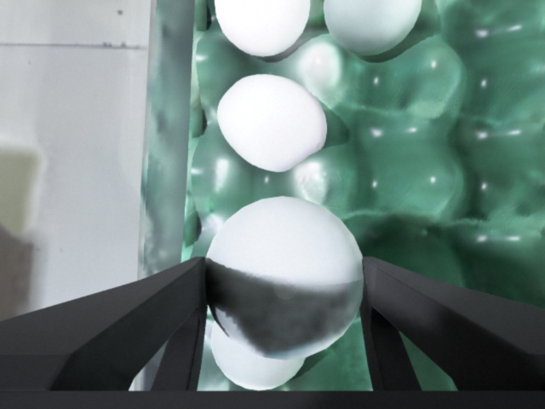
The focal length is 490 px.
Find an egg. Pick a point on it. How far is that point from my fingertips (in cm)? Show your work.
Where the fingertips would meet: pixel (283, 279), depth ~ 12.7 cm
Egg: pixel (273, 280), depth ~ 10.7 cm
Forward = object depth - fingertip depth = 10.7 - 12.7 = -2.0 cm
Right of the fingertips ~ -0.3 cm
Down from the fingertips ~ -0.3 cm
Total distance = sqrt(forward**2 + right**2 + down**2) = sqrt((-2.0)**2 + (-0.3)**2 + (-0.3)**2) = 2.0 cm
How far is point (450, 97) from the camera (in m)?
0.227
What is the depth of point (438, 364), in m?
0.073
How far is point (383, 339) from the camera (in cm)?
11.1
